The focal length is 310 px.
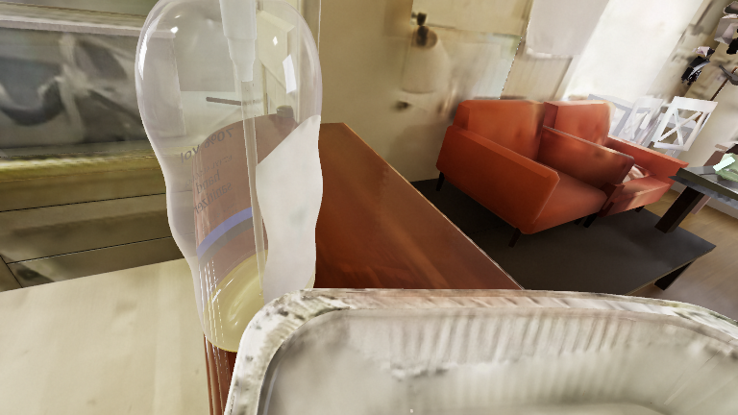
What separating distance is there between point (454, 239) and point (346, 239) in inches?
4.58

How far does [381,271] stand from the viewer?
0.938 feet

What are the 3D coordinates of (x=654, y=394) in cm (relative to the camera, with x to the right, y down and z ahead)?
(19.4, 12.7, 21.3)

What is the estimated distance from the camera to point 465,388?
0.194 m

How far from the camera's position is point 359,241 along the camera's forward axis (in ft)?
1.038

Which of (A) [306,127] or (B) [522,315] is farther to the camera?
(B) [522,315]

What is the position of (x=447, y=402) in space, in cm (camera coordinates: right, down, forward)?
(4.8, 12.1, 19.4)

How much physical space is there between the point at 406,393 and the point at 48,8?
3.710 feet

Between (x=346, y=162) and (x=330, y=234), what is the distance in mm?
165

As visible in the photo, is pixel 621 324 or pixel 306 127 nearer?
pixel 306 127

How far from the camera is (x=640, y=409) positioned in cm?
21.0

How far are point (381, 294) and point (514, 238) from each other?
1.461 m

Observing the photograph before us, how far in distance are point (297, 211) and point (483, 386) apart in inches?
6.19

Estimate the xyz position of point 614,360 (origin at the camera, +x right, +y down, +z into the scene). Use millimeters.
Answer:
(161, 101, 206)

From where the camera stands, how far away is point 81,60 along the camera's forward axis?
2.129 feet

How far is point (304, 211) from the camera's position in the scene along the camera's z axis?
178 millimetres

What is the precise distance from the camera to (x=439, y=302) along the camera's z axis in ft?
0.593

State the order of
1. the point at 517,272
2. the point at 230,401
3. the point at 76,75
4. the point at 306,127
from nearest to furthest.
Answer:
1. the point at 230,401
2. the point at 306,127
3. the point at 76,75
4. the point at 517,272

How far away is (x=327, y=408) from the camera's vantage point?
16.9 cm

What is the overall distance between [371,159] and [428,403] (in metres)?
0.342

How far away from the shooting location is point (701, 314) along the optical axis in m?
0.214

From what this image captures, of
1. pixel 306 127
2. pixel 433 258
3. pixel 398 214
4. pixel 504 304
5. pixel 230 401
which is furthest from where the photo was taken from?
pixel 398 214

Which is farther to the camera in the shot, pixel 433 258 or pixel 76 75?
pixel 76 75
